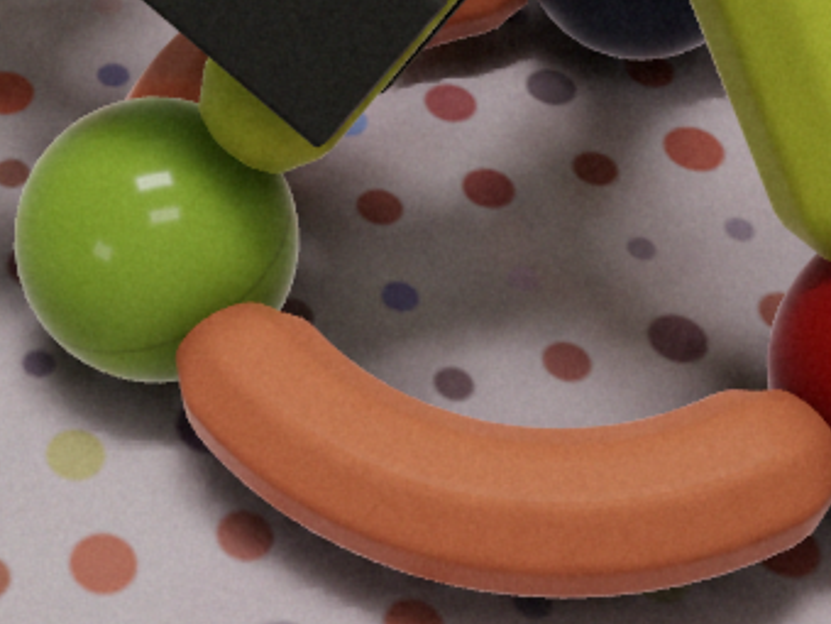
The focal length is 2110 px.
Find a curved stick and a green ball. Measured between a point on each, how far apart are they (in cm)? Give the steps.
Curved stick: at (529, 520), depth ≈ 22.6 cm
Green ball: at (204, 241), depth ≈ 24.3 cm
Offset in the image plane ≈ 4.7 cm
Depth offset = 24.3 - 22.6 = 1.7 cm
Total distance = √(offset in the image plane² + depth offset²) = √(4.7² + 1.7²) = 5.0 cm
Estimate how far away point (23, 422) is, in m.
0.26
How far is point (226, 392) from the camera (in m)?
0.24
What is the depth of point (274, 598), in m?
0.24
